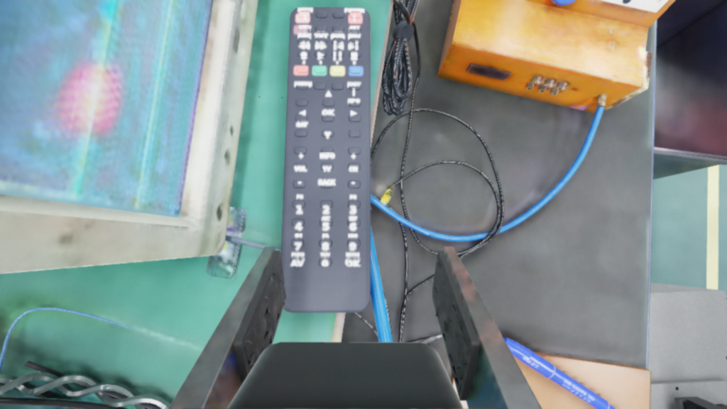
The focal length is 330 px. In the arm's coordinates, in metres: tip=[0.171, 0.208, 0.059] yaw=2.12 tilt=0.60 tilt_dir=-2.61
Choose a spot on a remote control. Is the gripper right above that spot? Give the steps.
Remote control: pixel (314, 275)
Going straight down, the gripper lands at: (359, 268)
Gap right in the picture ≈ -0.024 m
Gap up in the picture ≈ -0.003 m
Picture right, in the arm's axes = (cos(yaw), sin(yaw)) = (cos(2.12), sin(2.12)) = (-0.522, 0.853)
Picture up, in the arm's axes = (-sin(yaw), cos(yaw)) = (-0.853, -0.522)
Move = gap right × picture right + gap up × picture up = -0.024 × (-0.522, 0.853) + (-0.003) × (-0.853, -0.522) = (0.015, -0.019) m
Target = tip + move = (0.171, 0.208) + (0.015, -0.019) = (0.186, 0.189) m
Length of the move = √(0.015² + (-0.019)²) = 0.024 m
Lined up (within 0.02 m)? 0.024 ≥ 0.02, so no
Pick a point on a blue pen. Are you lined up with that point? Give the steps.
Blue pen: pixel (583, 392)
Going straight down, the gripper lands at: (359, 268)
Gap right in the picture ≈ 0.231 m
Gap up in the picture ≈ -0.136 m
Picture right, in the arm's axes = (cos(yaw), sin(yaw)) = (cos(2.12), sin(2.12)) = (-0.522, 0.853)
Picture up, in the arm's axes = (-sin(yaw), cos(yaw)) = (-0.853, -0.522)
Move = gap right × picture right + gap up × picture up = 0.231 × (-0.522, 0.853) + (-0.136) × (-0.853, -0.522) = (-0.005, 0.268) m
Target = tip + move = (0.171, 0.208) + (-0.005, 0.268) = (0.166, 0.476) m
Length of the move = √((-0.005)² + 0.268²) = 0.268 m
Lined up (within 0.02 m)? 0.268 ≥ 0.02, so no
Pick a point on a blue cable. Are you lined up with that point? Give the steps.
Blue cable: pixel (586, 148)
Going straight down, the gripper lands at: (359, 268)
Gap right in the picture ≈ 0.251 m
Gap up in the picture ≈ 0.122 m
Picture right, in the arm's axes = (cos(yaw), sin(yaw)) = (cos(2.12), sin(2.12)) = (-0.522, 0.853)
Picture up, in the arm's axes = (-sin(yaw), cos(yaw)) = (-0.853, -0.522)
Move = gap right × picture right + gap up × picture up = 0.251 × (-0.522, 0.853) + 0.122 × (-0.853, -0.522) = (-0.235, 0.150) m
Target = tip + move = (0.171, 0.208) + (-0.235, 0.150) = (-0.064, 0.358) m
Length of the move = √((-0.235)² + 0.150²) = 0.279 m
Lined up (within 0.02 m)? 0.279 ≥ 0.02, so no
